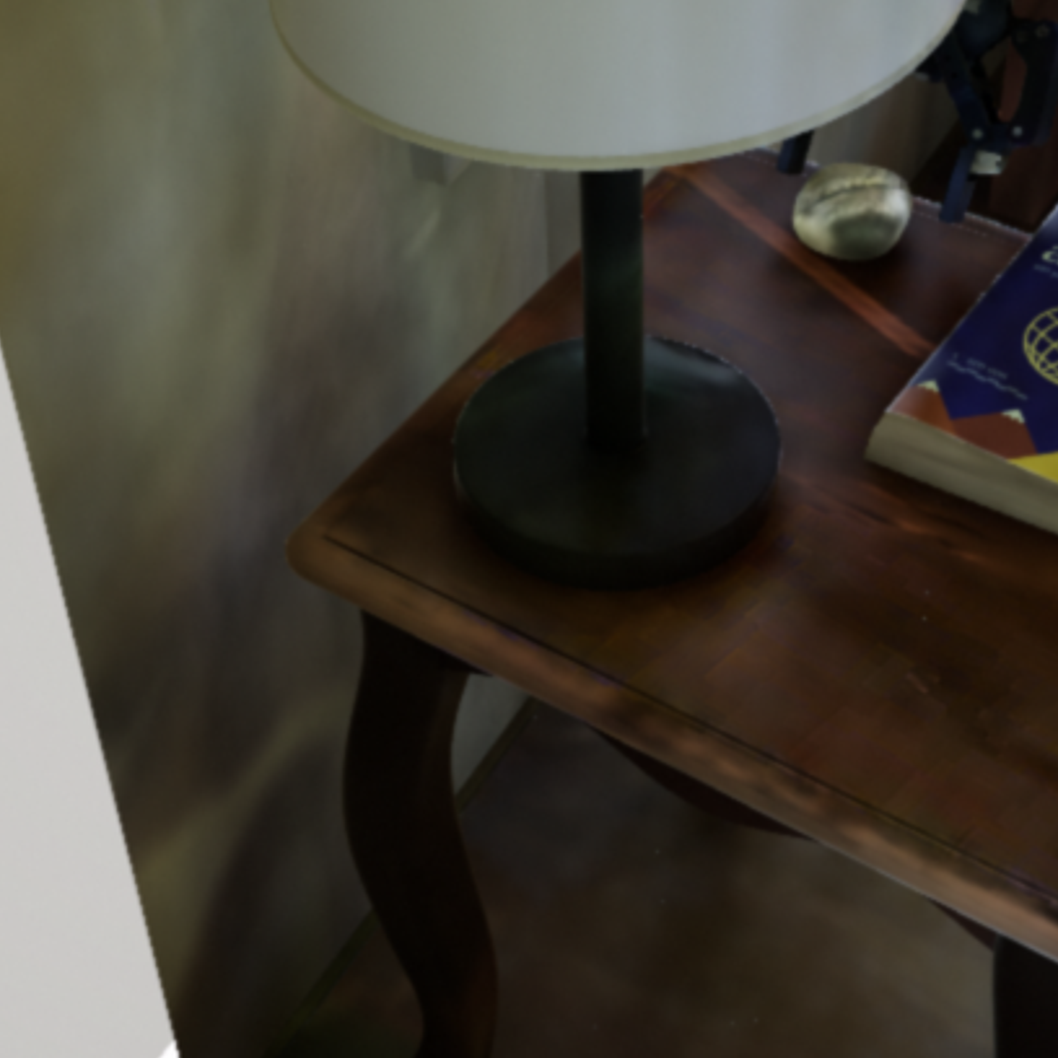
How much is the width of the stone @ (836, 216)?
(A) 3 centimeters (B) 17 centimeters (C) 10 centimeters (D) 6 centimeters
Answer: (D) 6 centimeters
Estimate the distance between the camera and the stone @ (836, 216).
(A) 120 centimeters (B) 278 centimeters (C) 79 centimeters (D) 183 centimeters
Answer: (A) 120 centimeters
